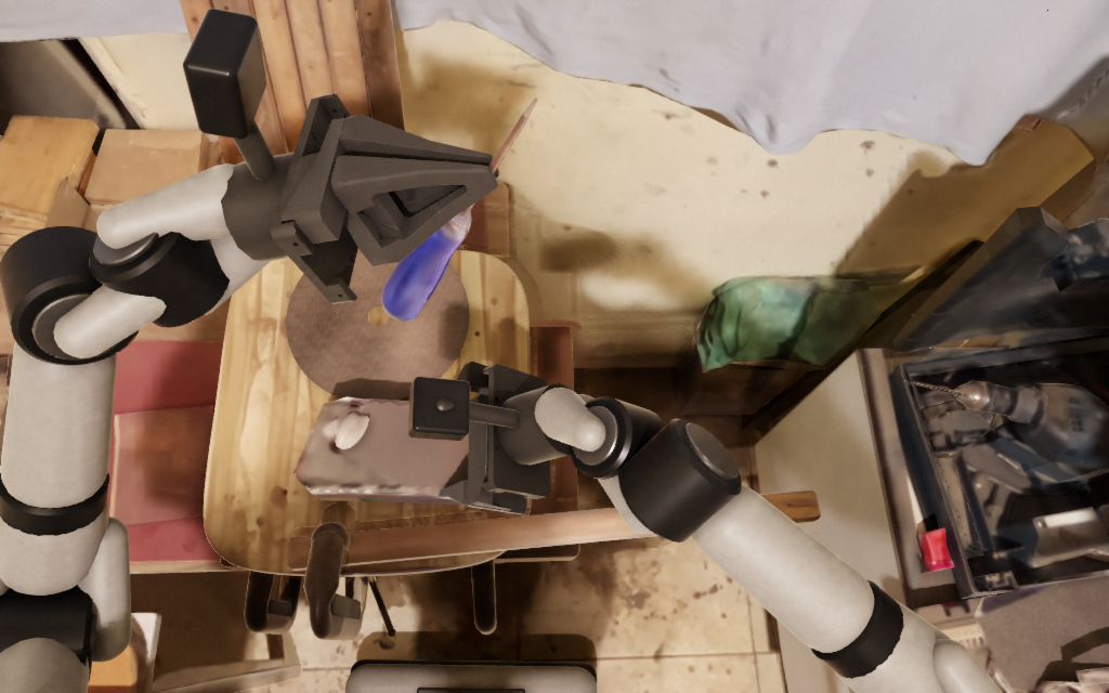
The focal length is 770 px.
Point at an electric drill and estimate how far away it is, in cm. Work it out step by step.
Position in the image: (1035, 443)
Edge pixels: (1007, 461), (1061, 383)
Size in the image = sqrt((1061 - 1007)^2 + (461 - 383)^2) = 95 px
True size: about 11.8 cm
Depth = focal length * true size / size in the image = 770 * 11.8 / 95 = 95.6 cm
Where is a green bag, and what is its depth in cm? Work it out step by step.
Position in the image: (736, 328)
Edge pixels: (700, 323), (873, 323)
Size in the image = 873 - 700 = 173 px
True size: about 33.1 cm
Depth = focal length * true size / size in the image = 770 * 33.1 / 173 = 147.3 cm
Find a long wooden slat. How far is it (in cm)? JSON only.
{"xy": [569, 525], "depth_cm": 68.2}
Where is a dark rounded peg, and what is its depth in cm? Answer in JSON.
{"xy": [482, 619], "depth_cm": 83.2}
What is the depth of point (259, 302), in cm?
76.0
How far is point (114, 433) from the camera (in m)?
0.93
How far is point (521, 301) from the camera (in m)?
0.78
